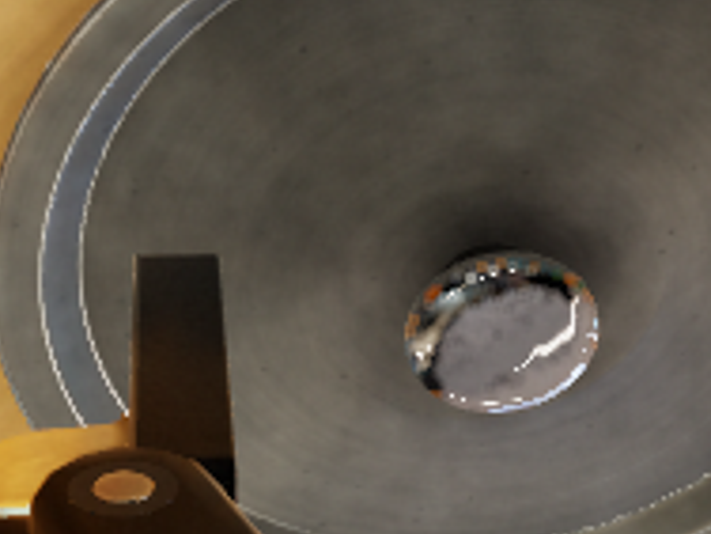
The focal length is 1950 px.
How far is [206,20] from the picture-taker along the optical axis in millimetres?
177

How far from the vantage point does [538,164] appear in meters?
0.187

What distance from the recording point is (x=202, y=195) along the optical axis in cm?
18.7

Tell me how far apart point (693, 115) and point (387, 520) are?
0.060 meters

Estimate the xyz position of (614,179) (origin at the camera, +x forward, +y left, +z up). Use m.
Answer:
(0.189, -0.025, 0.008)

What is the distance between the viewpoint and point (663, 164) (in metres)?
0.189

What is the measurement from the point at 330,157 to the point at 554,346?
1.09 inches

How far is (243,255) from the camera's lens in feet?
0.628

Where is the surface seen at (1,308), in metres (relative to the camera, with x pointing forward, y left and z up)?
(0.191, 0.035, -0.004)

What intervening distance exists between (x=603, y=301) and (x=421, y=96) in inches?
1.22

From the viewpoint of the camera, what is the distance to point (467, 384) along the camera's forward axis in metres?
0.189

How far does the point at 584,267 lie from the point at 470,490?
3.3cm

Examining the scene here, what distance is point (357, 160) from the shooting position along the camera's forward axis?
18.5 centimetres

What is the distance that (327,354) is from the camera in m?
0.199

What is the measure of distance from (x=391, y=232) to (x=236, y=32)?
26 mm

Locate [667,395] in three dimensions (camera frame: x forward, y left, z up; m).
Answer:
(0.209, -0.033, -0.013)

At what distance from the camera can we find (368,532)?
0.719 ft
